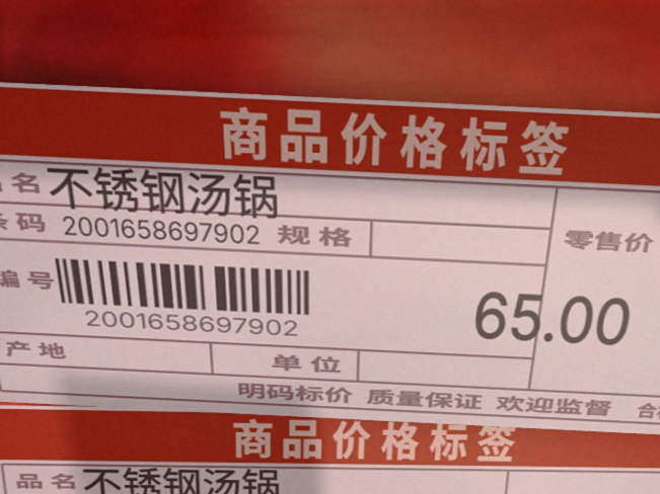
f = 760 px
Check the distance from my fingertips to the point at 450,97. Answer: 0.023 m.
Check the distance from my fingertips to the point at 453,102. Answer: 0.022 m.
